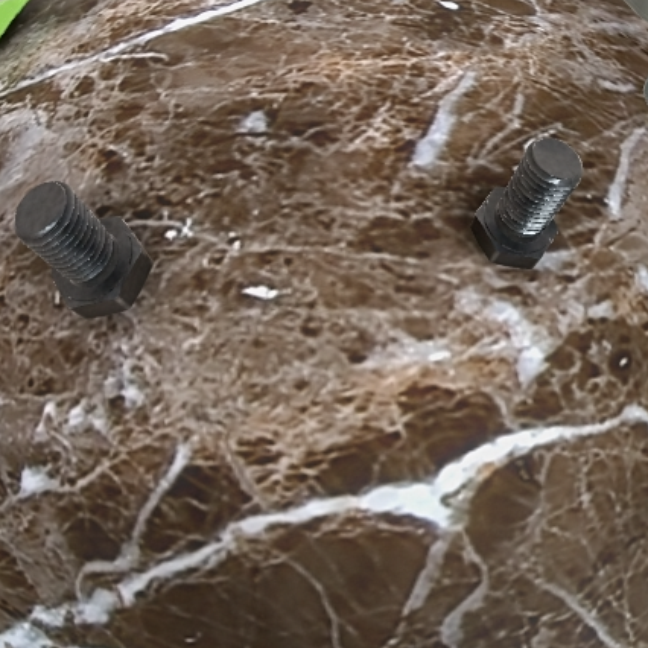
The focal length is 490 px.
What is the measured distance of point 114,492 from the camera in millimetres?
96

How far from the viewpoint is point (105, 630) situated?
0.282 feet

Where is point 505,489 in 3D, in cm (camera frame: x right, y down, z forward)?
(3.8, 3.4, 9.3)

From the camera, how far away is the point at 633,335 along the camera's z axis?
0.102 metres

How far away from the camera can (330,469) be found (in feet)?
0.315

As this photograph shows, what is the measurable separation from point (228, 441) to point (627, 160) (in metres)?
0.131

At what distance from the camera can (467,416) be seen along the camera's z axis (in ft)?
0.322

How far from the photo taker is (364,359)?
10.3 cm

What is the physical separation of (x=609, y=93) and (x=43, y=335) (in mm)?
178

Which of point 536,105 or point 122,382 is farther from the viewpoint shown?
point 536,105

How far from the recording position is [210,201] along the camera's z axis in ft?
0.384

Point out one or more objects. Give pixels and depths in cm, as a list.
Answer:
- black screw [50,216]: 8.0 cm

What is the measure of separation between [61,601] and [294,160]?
12.0 centimetres

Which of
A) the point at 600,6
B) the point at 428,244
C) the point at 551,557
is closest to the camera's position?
the point at 551,557

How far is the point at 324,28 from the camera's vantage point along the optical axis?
0.450ft

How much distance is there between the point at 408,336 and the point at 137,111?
0.101 metres

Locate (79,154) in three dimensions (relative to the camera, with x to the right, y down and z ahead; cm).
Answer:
(-7.0, -5.1, 12.6)

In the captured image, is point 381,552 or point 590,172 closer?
point 381,552
